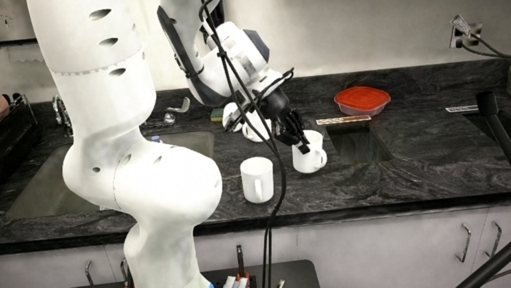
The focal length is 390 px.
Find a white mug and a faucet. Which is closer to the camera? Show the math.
White mug: pixel (259, 191), depth ~ 89.1 cm
Faucet: pixel (69, 129), depth ~ 133.9 cm
Compare the depths: 89.1 < 133.9
Closer: white mug
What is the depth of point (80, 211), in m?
1.219
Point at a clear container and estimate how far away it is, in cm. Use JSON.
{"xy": [346, 109], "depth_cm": 131.5}
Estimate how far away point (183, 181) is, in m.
0.498
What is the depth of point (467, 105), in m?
1.328
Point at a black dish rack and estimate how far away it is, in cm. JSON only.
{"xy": [14, 123], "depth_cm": 120.1}
